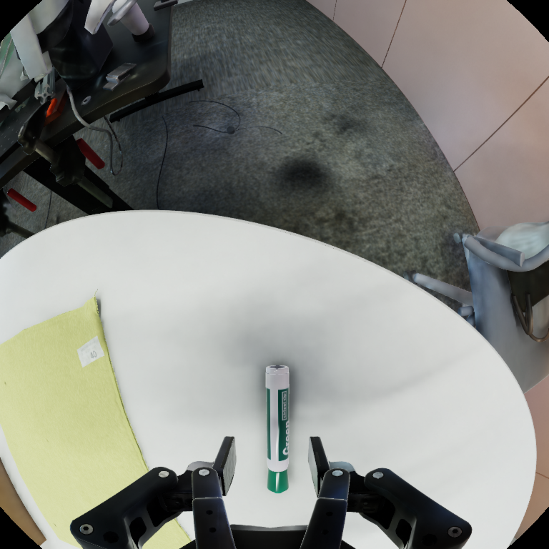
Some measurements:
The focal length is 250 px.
- nearest to cam (the green marker located at <276, 447>|the metal bracket located at <111, 86>): The green marker.
- camera-to-spot at <387, 176> distance: 101.9 cm.
- the grey cord located at <110, 136> z distance from camera: 26.3 cm.
- depth of the spot at <532, 196>: 58.2 cm.
- distance from the metal bracket located at <111, 86> to the grey cord located at <110, 136>: 7.7 cm.
- nearer item, the spot at <434, 58> vs the spot at <278, 310>: The spot at <278, 310>.
- the spot at <447, 290> behind the spot at <59, 385> (depth): 62.6 cm.
